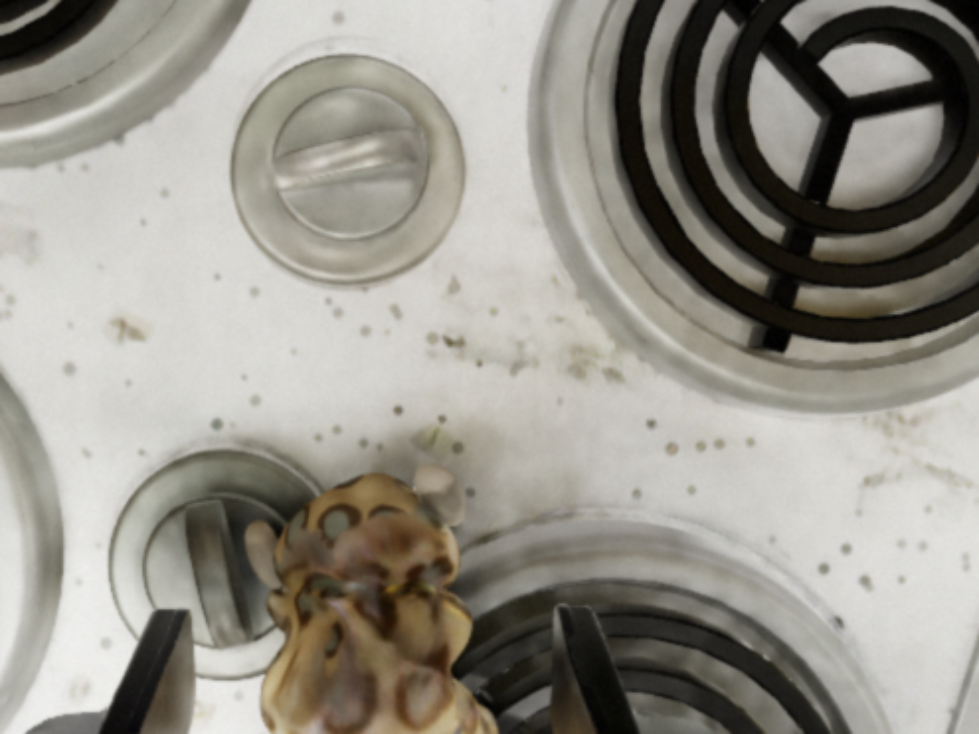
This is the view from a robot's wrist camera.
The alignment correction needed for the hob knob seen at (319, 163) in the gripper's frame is 0.01 metres to the left and 0.08 metres up.
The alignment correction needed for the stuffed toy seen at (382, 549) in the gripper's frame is 0.00 metres to the right and 0.01 metres up.
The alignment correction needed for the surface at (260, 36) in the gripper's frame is 0.03 metres to the left and 0.11 metres up.
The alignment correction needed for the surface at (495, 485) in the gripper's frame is 0.03 metres to the right and 0.01 metres up.
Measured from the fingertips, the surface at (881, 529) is 0.13 metres away.
